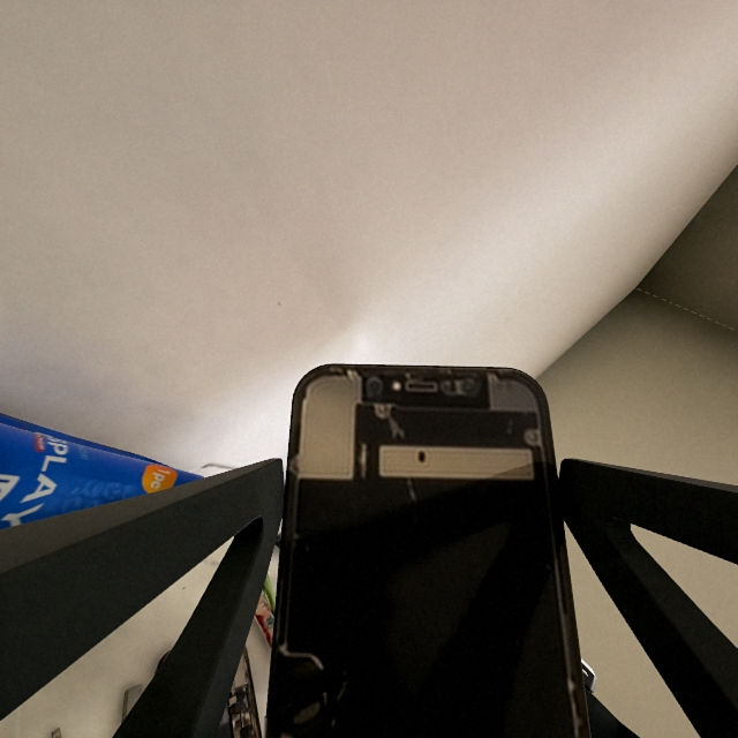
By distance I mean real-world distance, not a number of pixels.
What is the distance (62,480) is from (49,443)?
0.022 metres

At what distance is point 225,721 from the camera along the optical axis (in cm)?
17.8

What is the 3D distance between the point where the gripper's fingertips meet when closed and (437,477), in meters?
0.005

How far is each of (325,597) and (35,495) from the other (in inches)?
5.80

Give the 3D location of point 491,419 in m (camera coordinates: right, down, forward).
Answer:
(0.034, 0.014, 0.077)

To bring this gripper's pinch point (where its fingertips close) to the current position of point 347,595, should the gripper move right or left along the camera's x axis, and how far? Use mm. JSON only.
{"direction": "left", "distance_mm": 19}

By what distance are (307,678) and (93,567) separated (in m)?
0.067

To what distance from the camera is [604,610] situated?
44.45 inches

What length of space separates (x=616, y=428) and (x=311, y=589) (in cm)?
185.1

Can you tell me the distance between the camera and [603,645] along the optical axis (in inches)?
42.89

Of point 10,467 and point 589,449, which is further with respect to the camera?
point 589,449

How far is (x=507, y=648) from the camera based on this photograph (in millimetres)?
65

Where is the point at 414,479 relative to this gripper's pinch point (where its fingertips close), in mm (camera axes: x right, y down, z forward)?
(-2, 0, 0)

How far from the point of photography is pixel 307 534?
70mm

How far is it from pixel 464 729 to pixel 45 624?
3.41 inches

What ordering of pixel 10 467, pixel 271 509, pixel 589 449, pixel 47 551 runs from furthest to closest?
pixel 589 449 → pixel 10 467 → pixel 271 509 → pixel 47 551

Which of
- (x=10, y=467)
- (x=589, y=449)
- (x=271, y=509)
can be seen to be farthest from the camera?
(x=589, y=449)

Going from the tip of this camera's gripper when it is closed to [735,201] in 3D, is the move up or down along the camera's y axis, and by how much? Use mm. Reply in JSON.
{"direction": "up", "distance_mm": 725}

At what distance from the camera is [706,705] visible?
1.63 inches

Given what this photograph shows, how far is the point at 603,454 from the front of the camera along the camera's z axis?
1.359 meters

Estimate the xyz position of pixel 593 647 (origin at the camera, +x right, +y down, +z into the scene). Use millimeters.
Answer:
(896, 1112, 1094)

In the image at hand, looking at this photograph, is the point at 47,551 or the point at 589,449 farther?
the point at 589,449

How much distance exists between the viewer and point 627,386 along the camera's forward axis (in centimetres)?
145.7

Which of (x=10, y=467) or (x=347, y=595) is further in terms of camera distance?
(x=10, y=467)

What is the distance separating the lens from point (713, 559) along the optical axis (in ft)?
3.623

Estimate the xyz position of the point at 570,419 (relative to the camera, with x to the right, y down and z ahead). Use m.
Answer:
(1.078, 0.269, 1.469)

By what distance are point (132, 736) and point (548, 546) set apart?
0.084m
